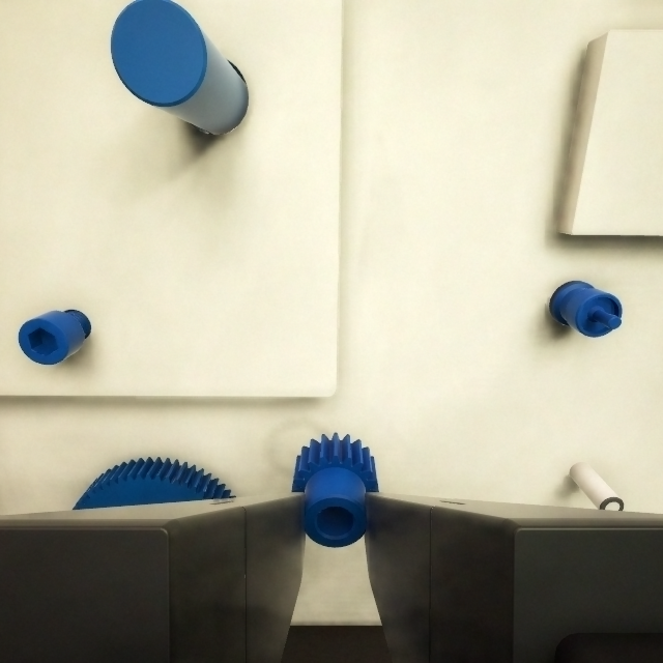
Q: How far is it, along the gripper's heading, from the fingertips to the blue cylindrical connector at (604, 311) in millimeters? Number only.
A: 18
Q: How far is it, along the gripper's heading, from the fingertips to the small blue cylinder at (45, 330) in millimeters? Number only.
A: 8
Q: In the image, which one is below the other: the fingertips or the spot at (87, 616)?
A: The spot at (87, 616)
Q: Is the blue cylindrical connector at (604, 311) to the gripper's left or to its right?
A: right
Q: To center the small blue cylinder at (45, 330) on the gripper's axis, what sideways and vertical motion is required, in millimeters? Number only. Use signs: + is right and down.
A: [-77, -44]
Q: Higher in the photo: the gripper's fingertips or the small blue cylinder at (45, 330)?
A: The small blue cylinder at (45, 330)
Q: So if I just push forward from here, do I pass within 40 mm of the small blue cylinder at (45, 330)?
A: No
